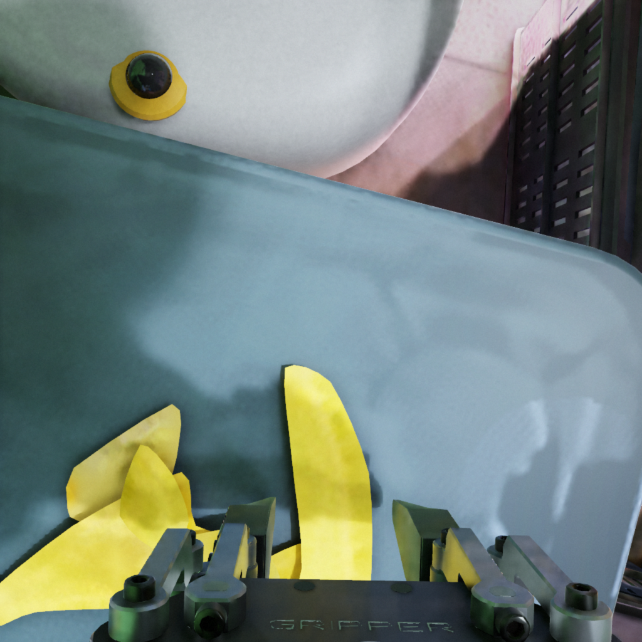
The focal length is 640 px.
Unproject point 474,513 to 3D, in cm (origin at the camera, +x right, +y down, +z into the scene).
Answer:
(5.7, 7.1, 23.8)

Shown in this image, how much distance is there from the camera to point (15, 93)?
2.187 ft

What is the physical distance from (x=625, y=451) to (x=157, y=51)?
550mm

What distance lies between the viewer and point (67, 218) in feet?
0.75

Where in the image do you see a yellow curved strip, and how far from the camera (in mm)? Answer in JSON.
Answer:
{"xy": [331, 446], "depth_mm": 229}

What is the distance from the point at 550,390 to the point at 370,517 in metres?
0.08

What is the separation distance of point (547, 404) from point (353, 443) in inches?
2.93

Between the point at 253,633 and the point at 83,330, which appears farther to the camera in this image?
the point at 83,330

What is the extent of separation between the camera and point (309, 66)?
0.62m

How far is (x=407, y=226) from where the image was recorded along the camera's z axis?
23.6cm

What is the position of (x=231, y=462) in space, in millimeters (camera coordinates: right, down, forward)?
(-32, 51, 232)

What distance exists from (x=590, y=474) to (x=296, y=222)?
144 millimetres

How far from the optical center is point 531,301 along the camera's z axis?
9.40 inches

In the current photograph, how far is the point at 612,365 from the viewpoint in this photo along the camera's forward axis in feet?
0.79

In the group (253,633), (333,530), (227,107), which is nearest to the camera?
(253,633)

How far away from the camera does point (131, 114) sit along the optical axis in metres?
0.61

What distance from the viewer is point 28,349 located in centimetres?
22.8

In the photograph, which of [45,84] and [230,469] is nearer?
[230,469]
